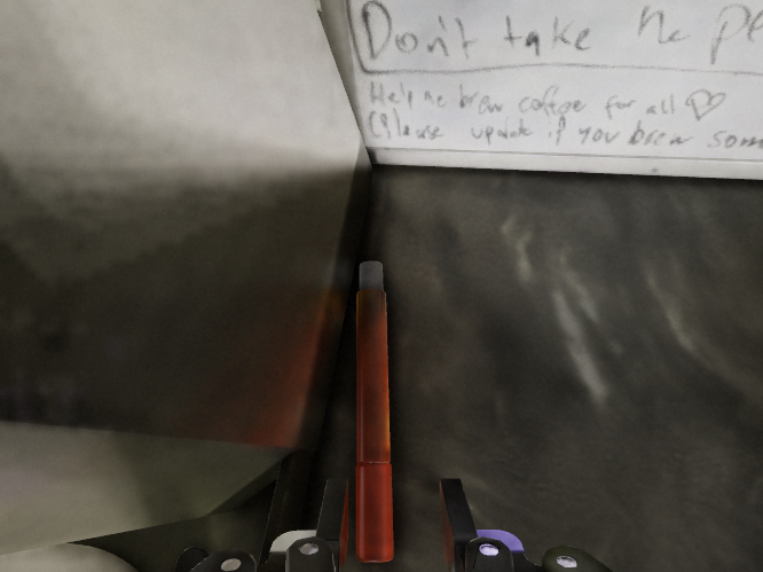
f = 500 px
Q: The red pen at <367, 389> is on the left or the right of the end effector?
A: Horizontally, the red pen at <367, 389> is offset from the gripper to the left.
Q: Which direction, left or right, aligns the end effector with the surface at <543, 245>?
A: Horizontally, the surface at <543, 245> is offset from the gripper to the right.
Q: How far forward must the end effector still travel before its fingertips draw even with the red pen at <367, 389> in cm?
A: Along the tool axis, the red pen at <367, 389> sits beyond the tool tip by 9.1cm.
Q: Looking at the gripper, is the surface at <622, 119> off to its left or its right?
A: In the photo, the surface at <622, 119> is found to the right of the gripper.
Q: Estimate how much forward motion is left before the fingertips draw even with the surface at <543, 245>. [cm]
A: The axial distance from the jaws to the surface at <543, 245> is 12.6cm.
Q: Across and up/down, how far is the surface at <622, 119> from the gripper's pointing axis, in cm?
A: To center the surface at <622, 119> on the tool axis, the gripper moves 13.2cm to the right and 16.1cm up.
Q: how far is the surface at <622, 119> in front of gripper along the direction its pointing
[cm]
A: The surface at <622, 119> lies ahead of the gripper tips, along the gripper axis, by 10.9cm.
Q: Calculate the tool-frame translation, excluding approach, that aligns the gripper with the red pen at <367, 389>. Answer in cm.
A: To line the gripper up with the red pen at <367, 389> in its own frame, it should move 1.2cm to the left and 1.5cm up.
